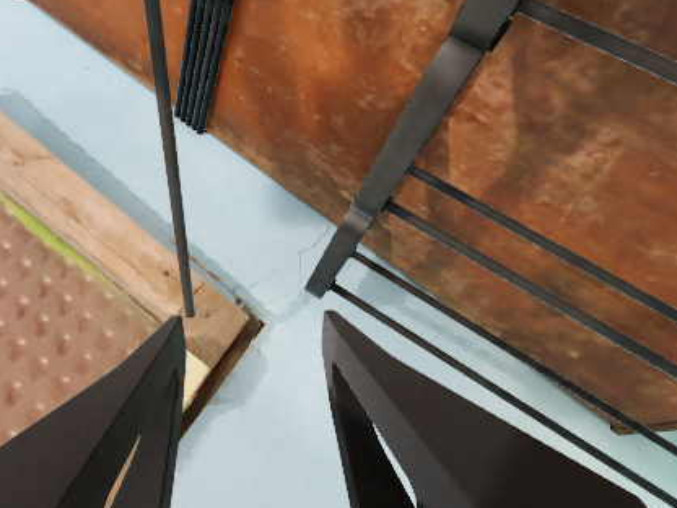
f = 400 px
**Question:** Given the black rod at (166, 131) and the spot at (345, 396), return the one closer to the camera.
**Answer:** the spot at (345, 396)

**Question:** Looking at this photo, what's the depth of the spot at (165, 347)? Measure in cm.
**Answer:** 8.5 cm

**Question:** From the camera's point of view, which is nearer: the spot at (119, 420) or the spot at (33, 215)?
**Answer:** the spot at (119, 420)

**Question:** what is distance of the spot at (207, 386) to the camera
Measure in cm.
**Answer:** 43.7 cm

